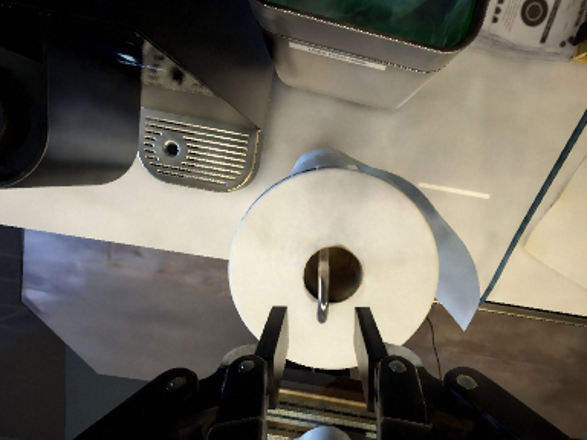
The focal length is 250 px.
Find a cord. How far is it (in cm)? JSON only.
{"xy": [567, 148], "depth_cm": 34.9}
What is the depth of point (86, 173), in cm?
23.1
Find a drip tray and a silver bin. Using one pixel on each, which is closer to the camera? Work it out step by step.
Drip tray: pixel (184, 162), depth ≈ 43.2 cm
Silver bin: pixel (346, 81), depth ≈ 37.2 cm
Depths: 37.2 < 43.2
Closer: silver bin
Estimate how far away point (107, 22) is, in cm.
14.1
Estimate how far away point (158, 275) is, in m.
1.42
